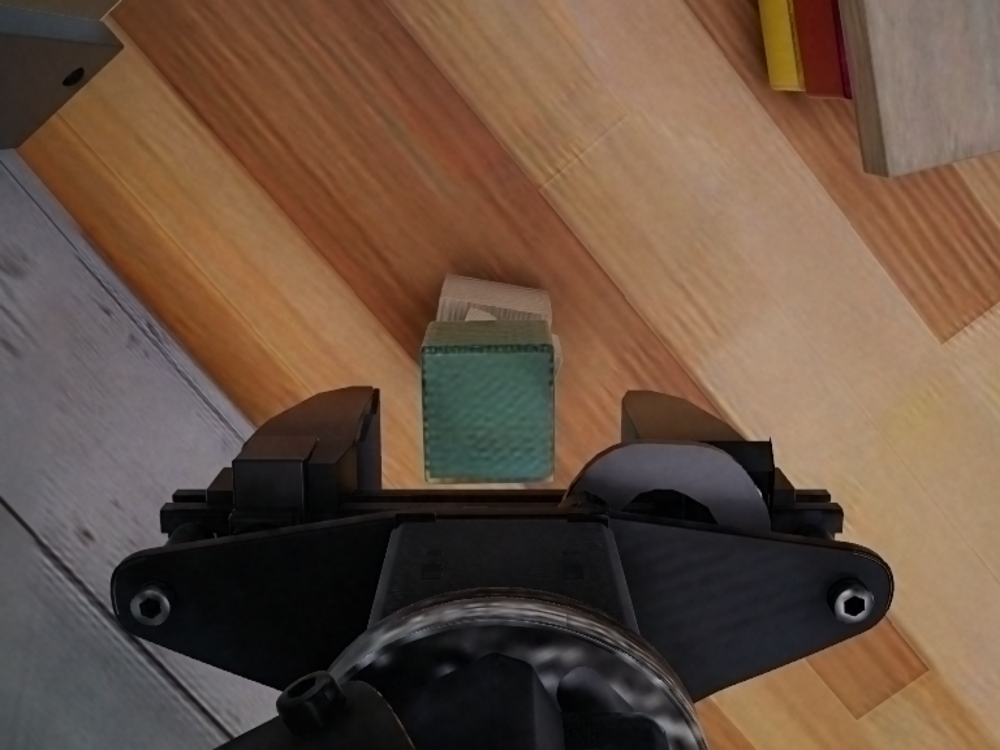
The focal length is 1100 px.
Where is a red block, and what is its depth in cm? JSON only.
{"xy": [824, 31], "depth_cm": 24.2}
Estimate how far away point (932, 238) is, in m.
0.307
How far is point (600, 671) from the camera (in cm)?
9.5
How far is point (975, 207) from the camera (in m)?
0.304
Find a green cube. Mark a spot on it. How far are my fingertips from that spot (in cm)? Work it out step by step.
Where the fingertips would meet: pixel (500, 439), depth ≈ 20.5 cm
Green cube: pixel (514, 391), depth ≈ 22.9 cm
Forward = object depth - fingertip depth = 22.9 - 20.5 = 2.4 cm
Right of the fingertips ≈ 0.3 cm
Down from the fingertips ≈ -0.9 cm
Straight-line distance = √(forward² + right² + down²) = √(2.4² + 0.3² + (-0.9)²) = 2.6 cm
